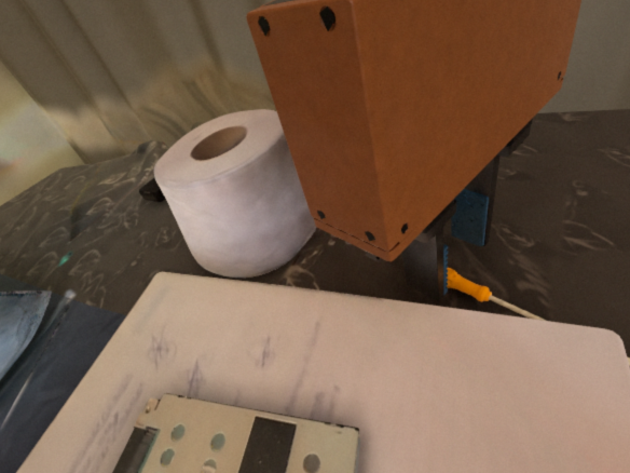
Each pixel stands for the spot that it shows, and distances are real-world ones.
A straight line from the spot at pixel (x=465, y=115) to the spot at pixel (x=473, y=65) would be 0.7 inches long.
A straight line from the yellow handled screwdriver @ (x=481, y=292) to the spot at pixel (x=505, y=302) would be 0.5 inches long.
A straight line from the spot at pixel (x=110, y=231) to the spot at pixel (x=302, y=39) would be 16.1 inches long.
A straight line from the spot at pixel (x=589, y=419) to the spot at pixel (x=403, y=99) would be 5.5 inches long.
